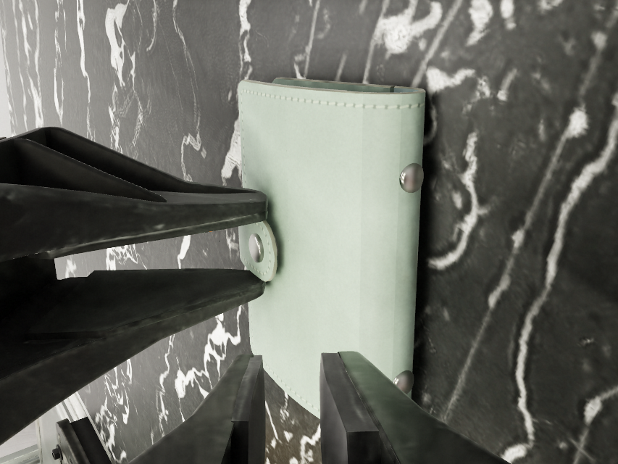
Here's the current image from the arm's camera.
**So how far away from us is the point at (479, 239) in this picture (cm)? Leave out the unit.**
15.8

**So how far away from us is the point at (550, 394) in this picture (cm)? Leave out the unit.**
15.1

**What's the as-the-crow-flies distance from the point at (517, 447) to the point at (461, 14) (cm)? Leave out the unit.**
11.2

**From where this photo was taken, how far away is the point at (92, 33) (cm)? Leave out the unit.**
34.7

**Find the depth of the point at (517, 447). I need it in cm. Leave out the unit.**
16.3

